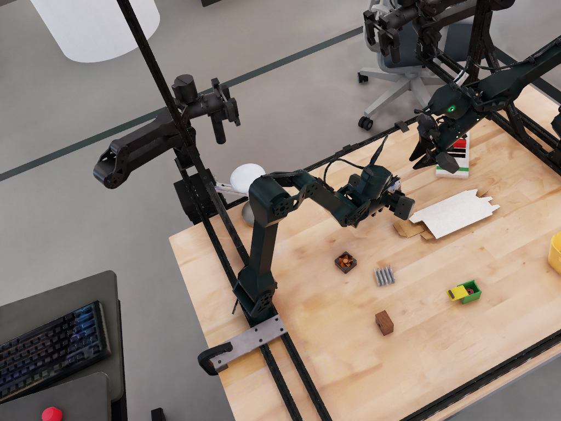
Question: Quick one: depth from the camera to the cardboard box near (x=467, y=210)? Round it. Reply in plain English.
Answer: About 4 feet from the camera.

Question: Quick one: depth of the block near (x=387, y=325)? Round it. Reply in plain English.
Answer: About 3 feet from the camera.

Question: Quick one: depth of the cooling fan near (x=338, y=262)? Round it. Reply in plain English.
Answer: About 4 feet from the camera.

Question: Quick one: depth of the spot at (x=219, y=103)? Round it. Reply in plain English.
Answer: About 5 feet from the camera.

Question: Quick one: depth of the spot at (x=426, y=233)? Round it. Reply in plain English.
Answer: About 4 feet from the camera.

